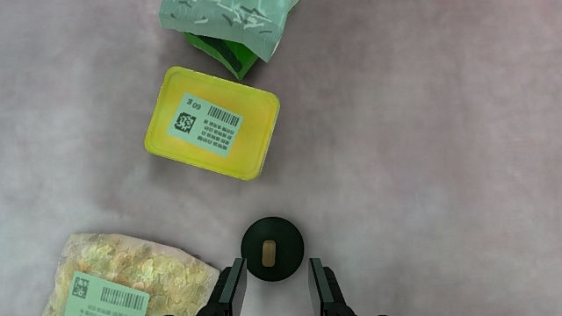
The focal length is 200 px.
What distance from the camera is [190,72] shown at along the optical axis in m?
0.154

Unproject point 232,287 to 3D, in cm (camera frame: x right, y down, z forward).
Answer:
(-2.6, 6.8, 10.6)

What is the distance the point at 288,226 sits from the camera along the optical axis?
18.9 centimetres

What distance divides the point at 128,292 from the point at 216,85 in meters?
0.184

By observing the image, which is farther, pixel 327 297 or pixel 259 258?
pixel 259 258

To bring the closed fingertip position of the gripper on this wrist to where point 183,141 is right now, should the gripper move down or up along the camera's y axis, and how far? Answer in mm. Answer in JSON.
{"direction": "up", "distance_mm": 88}

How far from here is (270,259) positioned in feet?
0.575

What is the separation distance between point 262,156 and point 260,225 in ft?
0.243

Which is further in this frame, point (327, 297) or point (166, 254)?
point (166, 254)

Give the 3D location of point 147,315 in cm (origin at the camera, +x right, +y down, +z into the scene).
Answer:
(-11.4, 13.4, 17.2)

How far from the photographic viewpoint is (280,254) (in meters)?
0.185

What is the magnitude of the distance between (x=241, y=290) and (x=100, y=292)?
0.138 metres

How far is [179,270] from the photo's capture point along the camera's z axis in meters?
0.183

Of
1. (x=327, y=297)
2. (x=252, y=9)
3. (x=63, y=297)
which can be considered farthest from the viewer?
(x=63, y=297)

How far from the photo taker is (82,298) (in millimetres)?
169

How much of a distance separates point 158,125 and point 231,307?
131mm

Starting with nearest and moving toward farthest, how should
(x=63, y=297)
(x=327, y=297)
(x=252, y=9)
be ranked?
1. (x=327, y=297)
2. (x=252, y=9)
3. (x=63, y=297)

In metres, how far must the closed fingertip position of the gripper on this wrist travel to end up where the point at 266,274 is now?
0.065

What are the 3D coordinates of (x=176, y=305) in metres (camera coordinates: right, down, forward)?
(-0.091, 0.128, 0.175)

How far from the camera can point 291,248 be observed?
0.186 m

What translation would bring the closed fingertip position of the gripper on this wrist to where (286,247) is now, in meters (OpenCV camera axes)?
(0.008, 0.007, 0.056)

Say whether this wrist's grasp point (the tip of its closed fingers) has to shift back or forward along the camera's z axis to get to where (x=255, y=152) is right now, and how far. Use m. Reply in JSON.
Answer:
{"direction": "forward", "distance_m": 0.023}

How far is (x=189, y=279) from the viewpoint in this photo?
0.600ft

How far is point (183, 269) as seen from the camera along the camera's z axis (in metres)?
0.185

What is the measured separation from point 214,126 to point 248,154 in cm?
3.3

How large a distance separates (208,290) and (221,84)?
0.185m

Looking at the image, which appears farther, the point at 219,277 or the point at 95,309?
the point at 95,309
